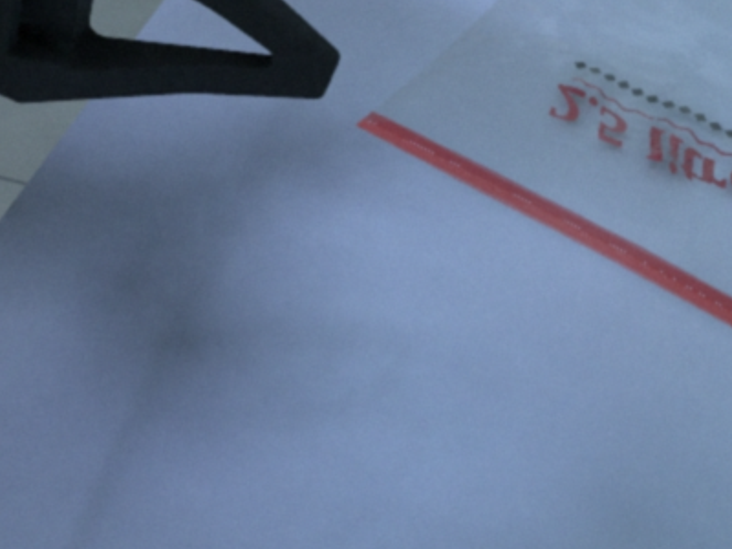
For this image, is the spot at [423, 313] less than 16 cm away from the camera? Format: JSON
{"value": false}
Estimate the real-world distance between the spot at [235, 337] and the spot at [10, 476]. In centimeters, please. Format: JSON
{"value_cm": 9.6}
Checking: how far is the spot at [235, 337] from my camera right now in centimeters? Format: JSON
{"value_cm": 37.2}
